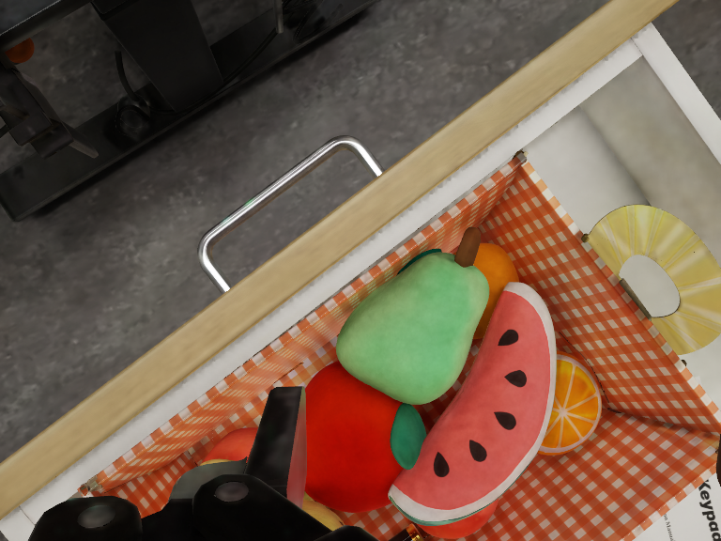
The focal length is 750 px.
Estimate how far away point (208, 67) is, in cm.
94.7
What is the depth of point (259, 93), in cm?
115.8
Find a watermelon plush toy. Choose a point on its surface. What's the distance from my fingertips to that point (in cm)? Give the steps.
Where the fingertips would meet: pixel (501, 403), depth ≈ 17.0 cm
Watermelon plush toy: pixel (520, 392), depth ≈ 38.2 cm
Ahead = object depth - fingertip depth = 38.2 - 17.0 = 21.2 cm
Right of the fingertips ≈ 5.0 cm
Down from the fingertips ≈ 3.2 cm
Distance = √(ahead² + right² + down²) = √(21.2² + 5.0² + 3.2²) = 22.0 cm
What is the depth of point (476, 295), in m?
0.37
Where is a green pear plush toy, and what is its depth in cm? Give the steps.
Location: (431, 341)
Opposite edges: (366, 384), (480, 270)
Size in pixels = √((480 - 366)² + (384 - 270)²) = 161 px
Real size ≈ 8.0 cm
Distance = focal length × real size / size in pixels = 750 × 8.0 / 161 = 37.3 cm
